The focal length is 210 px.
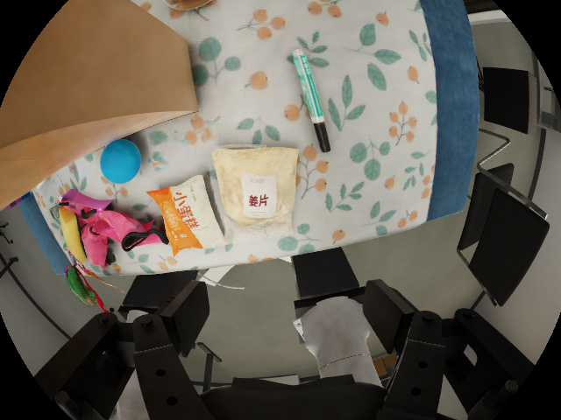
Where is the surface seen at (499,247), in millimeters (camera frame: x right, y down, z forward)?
(902, 154, 491)

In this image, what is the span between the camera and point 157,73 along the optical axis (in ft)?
0.431

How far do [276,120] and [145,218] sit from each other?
26.7 centimetres

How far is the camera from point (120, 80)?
0.282 feet

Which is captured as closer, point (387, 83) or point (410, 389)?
point (410, 389)

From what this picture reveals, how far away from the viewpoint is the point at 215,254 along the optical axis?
34.6 cm

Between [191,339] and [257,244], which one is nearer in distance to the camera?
[191,339]

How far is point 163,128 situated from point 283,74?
0.578 feet

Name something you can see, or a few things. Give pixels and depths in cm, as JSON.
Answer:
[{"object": "clear snack bag", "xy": [242, 178], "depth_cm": 24.9}, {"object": "pink cloth", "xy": [121, 234], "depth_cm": 23.7}, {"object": "blue ball", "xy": [117, 158], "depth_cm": 19.5}, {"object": "colourful feather toy", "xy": [73, 275], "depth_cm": 26.1}]

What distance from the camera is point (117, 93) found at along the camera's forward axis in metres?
0.084

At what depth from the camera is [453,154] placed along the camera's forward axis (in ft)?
0.944

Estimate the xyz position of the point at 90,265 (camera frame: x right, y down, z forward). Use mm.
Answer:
(-474, 139, 345)

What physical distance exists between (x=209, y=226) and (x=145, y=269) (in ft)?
0.705

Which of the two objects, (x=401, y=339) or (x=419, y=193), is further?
(x=419, y=193)

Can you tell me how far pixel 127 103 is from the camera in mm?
94

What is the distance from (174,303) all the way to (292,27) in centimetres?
30.2

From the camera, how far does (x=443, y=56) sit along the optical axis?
7.82 inches

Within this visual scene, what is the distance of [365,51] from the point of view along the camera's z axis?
20.7cm
